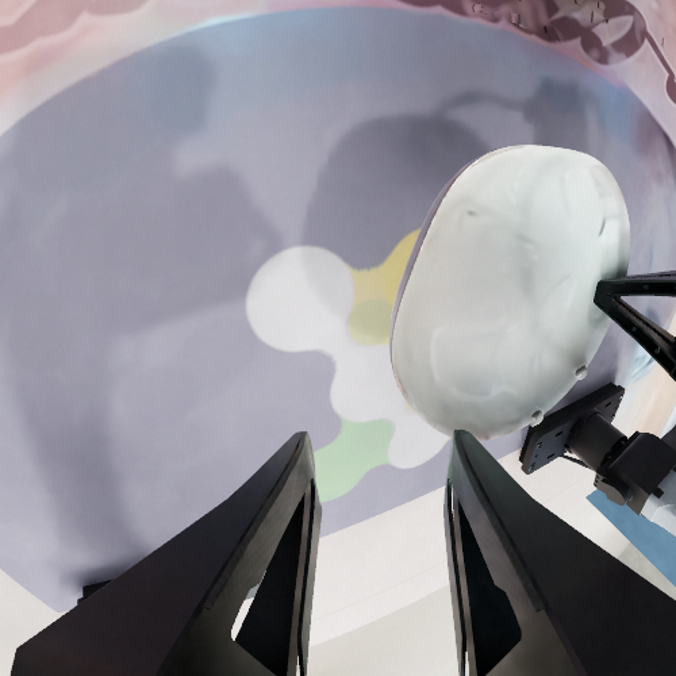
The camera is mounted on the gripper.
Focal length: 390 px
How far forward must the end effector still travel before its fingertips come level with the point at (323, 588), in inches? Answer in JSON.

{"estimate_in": 5}

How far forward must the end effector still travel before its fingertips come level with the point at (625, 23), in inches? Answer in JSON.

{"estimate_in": 11}

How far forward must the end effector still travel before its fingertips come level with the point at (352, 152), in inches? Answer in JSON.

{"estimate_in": 6}

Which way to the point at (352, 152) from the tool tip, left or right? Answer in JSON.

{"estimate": "left"}

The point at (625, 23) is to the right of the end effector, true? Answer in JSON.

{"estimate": true}

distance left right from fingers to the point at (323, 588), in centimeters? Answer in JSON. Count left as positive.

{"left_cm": 7}

